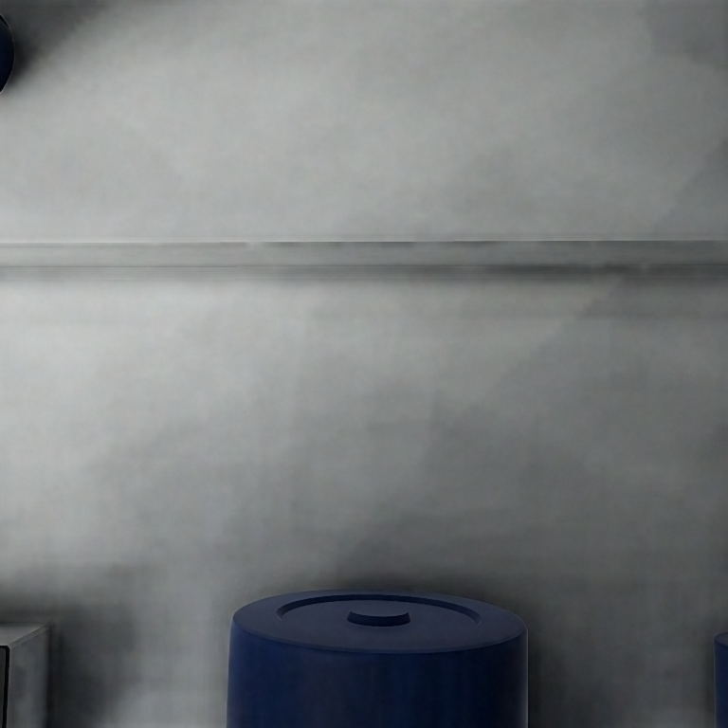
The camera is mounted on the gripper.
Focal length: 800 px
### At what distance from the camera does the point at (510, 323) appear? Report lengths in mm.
approximately 111mm

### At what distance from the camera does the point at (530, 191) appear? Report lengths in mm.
approximately 99mm

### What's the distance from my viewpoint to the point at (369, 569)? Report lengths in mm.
approximately 108mm

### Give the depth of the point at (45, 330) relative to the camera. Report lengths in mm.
approximately 113mm

